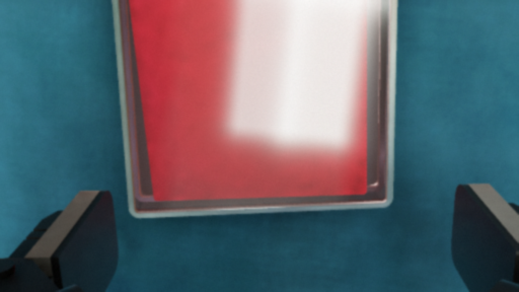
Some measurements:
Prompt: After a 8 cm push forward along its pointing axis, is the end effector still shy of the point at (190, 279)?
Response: no

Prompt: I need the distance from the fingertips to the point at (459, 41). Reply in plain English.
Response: The distance from the fingertips to the point at (459, 41) is 7.5 cm.

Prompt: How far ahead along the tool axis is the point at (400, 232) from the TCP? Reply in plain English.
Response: Measured along the approach axis, the fingertips are short of the point at (400, 232) by 3.5 cm.

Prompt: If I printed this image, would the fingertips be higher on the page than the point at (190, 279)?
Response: Yes.

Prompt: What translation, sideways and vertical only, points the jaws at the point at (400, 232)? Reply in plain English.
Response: Before approaching the point at (400, 232), the arm must first move 3.9 cm to the right and 2.2 cm down.

